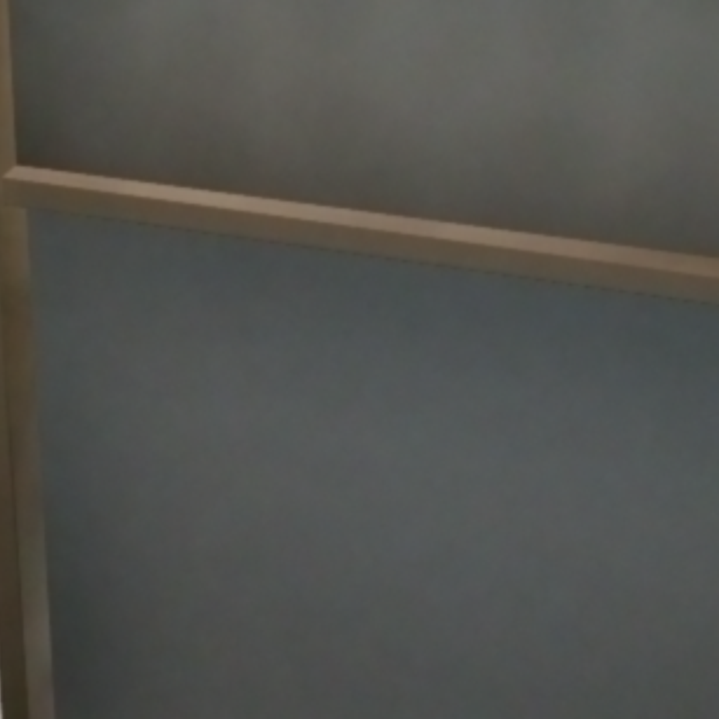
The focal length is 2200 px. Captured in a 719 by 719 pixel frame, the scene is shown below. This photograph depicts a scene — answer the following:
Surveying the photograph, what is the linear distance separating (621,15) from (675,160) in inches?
1.70

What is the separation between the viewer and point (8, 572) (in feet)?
2.355

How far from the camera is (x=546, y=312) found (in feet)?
2.125

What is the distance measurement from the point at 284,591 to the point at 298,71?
178 millimetres

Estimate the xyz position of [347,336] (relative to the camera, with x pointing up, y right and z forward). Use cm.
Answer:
(0.7, -0.4, 67.0)

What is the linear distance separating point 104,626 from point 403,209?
0.641 feet

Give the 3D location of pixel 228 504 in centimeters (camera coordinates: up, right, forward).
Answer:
(-4.7, -4.2, 70.8)

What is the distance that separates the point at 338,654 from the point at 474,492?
0.081 meters

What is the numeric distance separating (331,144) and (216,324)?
7.5cm

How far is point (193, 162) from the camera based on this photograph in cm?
65.5

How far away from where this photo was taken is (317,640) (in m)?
0.720

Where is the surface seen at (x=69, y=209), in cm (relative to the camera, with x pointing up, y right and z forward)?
(4.5, -8.7, 66.1)

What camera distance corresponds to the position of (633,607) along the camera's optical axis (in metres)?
0.681

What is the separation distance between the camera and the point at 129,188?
0.657 metres

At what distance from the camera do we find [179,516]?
2.347ft

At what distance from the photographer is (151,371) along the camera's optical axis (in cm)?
69.5

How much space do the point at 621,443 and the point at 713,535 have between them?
4.0cm

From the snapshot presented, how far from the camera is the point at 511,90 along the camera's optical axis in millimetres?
618
